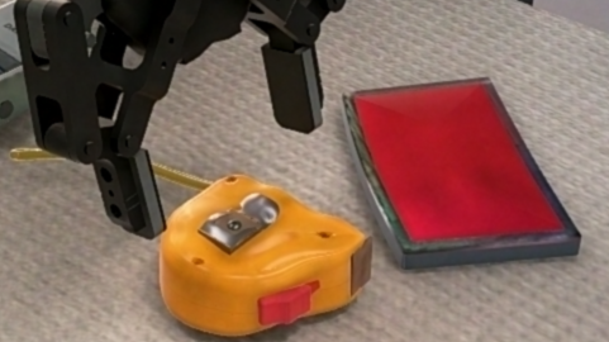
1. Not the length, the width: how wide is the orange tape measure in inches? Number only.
3.5
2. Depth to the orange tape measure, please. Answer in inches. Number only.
21.4
